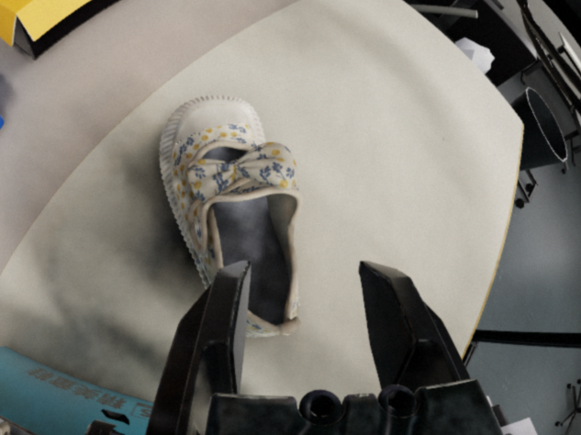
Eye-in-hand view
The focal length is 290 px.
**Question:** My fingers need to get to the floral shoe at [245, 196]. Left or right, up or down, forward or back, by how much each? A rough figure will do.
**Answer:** 0.03 m to the left / 0.01 m up / 0.04 m forward

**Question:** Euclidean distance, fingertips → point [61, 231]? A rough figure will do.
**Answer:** 0.20 m

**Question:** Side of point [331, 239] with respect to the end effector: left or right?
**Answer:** right

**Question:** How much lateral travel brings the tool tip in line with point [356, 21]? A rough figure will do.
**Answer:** 0.09 m to the right

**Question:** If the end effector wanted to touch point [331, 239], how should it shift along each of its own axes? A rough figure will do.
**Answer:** 0.03 m to the right / 0.05 m down / 0.12 m forward

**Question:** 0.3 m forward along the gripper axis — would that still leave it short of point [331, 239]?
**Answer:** nope

